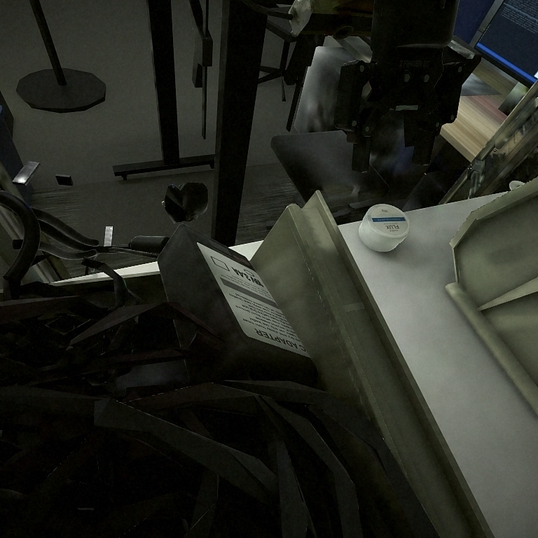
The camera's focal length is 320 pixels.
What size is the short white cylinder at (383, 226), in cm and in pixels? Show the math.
True size ≈ 6.4 cm
Edges: (365, 245), (400, 210)
Size in pixels = √((400 − 365)² + (245 − 210)²) = 49 px
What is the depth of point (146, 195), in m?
1.820
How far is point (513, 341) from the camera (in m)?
0.324
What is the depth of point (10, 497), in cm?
7.3
